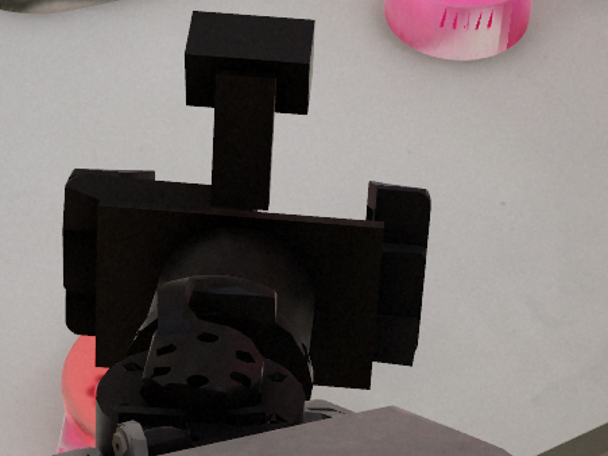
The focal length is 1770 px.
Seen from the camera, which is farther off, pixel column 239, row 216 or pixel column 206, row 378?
Pixel column 239, row 216.
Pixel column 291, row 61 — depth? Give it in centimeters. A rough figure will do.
59 cm.
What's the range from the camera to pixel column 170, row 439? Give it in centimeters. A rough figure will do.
49 cm.
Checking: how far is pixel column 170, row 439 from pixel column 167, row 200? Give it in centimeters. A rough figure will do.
17 cm.
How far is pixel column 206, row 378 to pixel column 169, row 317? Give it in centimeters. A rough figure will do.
4 cm.
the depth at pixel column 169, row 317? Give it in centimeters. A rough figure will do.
53 cm.
